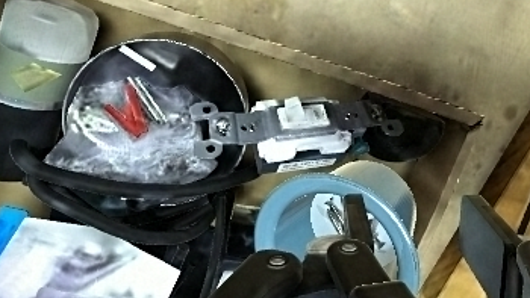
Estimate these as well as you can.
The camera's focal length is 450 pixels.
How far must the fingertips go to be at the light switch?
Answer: roughly 0.073 m
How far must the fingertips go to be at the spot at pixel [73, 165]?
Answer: roughly 0.153 m
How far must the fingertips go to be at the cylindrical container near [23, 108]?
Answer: roughly 0.172 m
